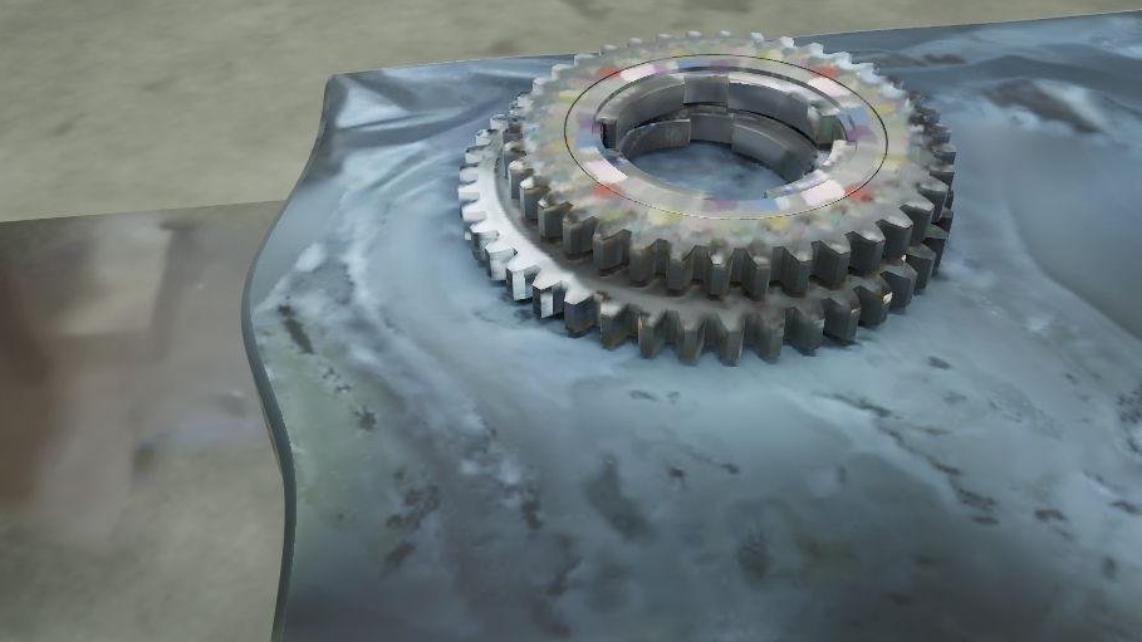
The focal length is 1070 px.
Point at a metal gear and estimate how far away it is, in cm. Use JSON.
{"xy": [628, 221], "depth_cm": 20.8}
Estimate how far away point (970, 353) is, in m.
0.20
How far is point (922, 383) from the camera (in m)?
0.20
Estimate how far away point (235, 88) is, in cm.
175.9
